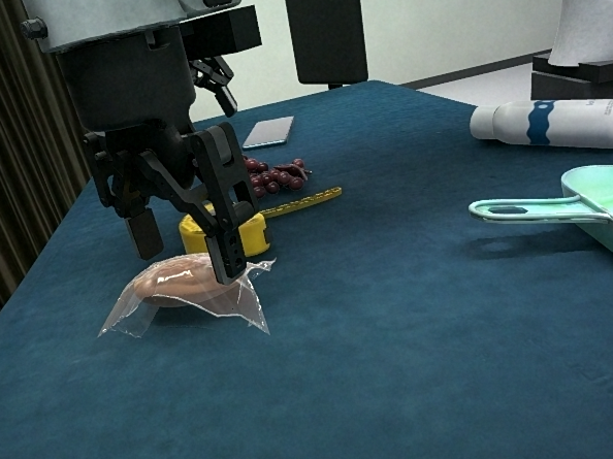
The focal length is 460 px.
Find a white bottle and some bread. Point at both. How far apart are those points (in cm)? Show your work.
White bottle: at (607, 123), depth: about 43.2 cm
Bread: at (200, 303), depth: about 29.4 cm
Offset across the image: about 39.2 cm
Depth offset = 43.2 - 29.4 = 13.8 cm
Distance = sqrt(offset across the image^2 + depth offset^2) = sqrt(39.2^2 + 13.8^2) = 41.6 cm
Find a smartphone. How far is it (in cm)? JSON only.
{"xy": [281, 126], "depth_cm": 79.8}
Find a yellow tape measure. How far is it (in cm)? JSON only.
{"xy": [257, 227], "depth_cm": 39.6}
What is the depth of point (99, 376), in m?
0.301
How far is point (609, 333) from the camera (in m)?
0.244
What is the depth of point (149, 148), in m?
0.290
